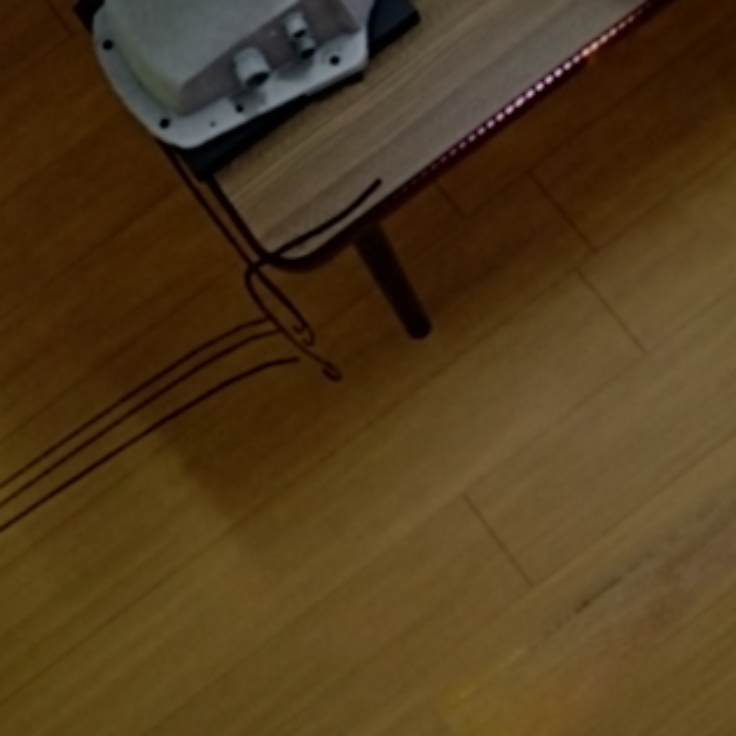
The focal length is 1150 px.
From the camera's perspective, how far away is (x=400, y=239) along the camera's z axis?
1596 mm

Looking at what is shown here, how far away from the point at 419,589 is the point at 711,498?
39.7 centimetres

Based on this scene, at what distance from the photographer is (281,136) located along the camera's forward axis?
2.769ft

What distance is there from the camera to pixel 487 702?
1484 mm

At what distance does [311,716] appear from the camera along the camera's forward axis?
4.968ft

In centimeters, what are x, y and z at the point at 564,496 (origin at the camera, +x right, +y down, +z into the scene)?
(25.8, 16.8, 150.9)

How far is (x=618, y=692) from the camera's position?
1462 millimetres

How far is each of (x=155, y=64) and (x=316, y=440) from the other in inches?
33.41

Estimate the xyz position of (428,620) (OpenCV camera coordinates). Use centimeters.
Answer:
(8.0, 32.8, 151.1)

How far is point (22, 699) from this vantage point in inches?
62.02

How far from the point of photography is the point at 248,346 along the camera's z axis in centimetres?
160.5

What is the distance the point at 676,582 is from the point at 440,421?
1.203ft

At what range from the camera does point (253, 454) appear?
1580 millimetres

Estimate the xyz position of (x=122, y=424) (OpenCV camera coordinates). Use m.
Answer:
(-0.343, 0.077, 1.615)

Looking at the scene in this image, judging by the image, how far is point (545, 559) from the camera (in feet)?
4.921
